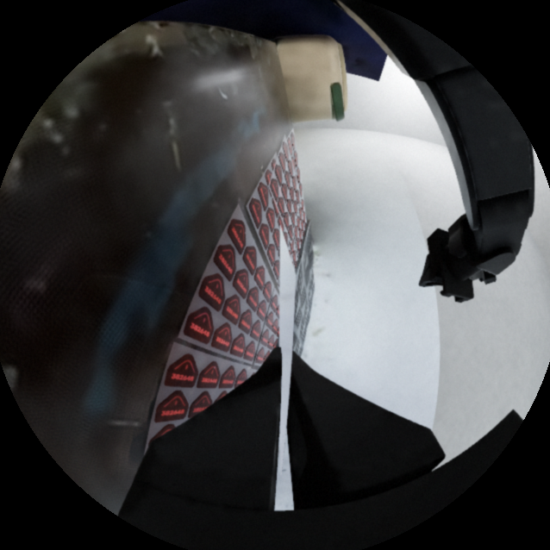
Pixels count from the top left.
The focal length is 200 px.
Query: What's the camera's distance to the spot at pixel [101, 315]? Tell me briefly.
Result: 64 millimeters or so.
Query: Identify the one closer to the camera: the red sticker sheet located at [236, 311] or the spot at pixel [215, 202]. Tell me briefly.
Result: The spot at pixel [215, 202] is the nearer one.
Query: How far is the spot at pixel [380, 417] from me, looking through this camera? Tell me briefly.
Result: Depth: 26 millimeters.
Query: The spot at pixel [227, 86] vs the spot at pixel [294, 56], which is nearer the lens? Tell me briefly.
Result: The spot at pixel [227, 86] sits closer.
